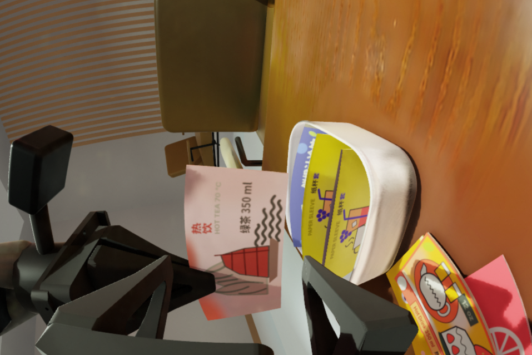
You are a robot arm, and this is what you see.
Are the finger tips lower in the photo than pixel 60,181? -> Yes.
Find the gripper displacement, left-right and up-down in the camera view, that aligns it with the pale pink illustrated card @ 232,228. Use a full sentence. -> The gripper is lined up with the pale pink illustrated card @ 232,228 once it moves 3 millimeters to the left and 10 millimeters up.
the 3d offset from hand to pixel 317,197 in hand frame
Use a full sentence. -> My fingers reach pixel 317,197 once I move 60 millimeters to the right, 3 millimeters up and 78 millimeters forward.
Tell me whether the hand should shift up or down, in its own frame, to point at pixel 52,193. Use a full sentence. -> In the end effector's frame, the vertical direction toward pixel 52,193 is up.
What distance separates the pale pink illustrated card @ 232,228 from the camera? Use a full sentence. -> The camera is separated from the pale pink illustrated card @ 232,228 by 167 millimeters.
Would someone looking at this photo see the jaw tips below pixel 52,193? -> Yes.
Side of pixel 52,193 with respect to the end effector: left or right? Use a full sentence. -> In the photo, pixel 52,193 is found to the left of the gripper.
